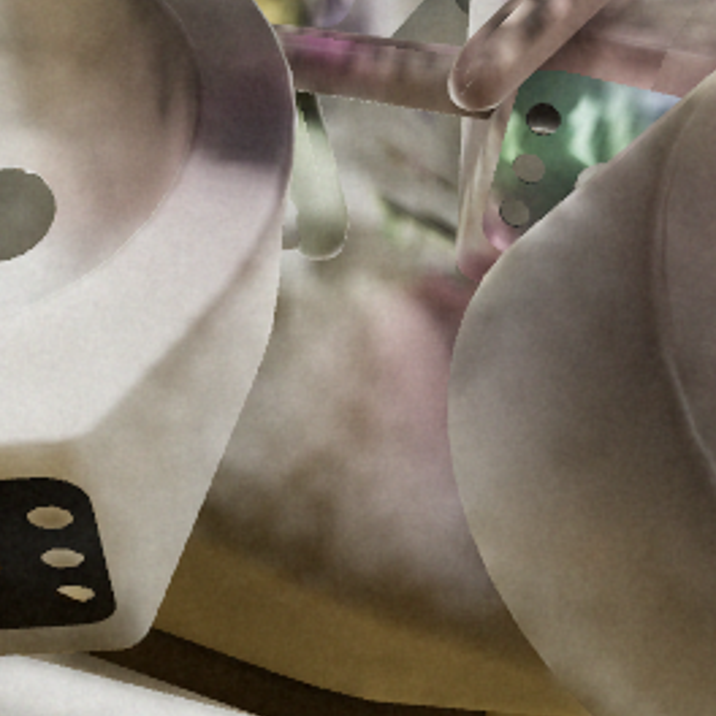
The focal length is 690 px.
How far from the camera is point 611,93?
0.147m

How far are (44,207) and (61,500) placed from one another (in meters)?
0.115

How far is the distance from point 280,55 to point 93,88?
0.152 feet

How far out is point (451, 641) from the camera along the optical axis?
0.208 m

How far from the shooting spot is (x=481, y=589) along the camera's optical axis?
19.9 centimetres

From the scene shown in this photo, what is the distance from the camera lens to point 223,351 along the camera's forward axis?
114 millimetres

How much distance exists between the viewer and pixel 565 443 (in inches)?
4.41

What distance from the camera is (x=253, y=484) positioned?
0.619 ft

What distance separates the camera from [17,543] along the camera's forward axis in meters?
0.099

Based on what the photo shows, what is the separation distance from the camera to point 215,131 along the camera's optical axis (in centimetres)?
10.7

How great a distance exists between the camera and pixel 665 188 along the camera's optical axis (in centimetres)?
10.2

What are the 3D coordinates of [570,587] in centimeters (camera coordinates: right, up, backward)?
(2.8, -3.3, -12.0)

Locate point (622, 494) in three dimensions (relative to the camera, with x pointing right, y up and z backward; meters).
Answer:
(0.031, -0.016, -0.103)

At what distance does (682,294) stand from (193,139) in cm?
7.0

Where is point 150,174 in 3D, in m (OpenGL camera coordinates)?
(-0.041, 0.036, -0.127)
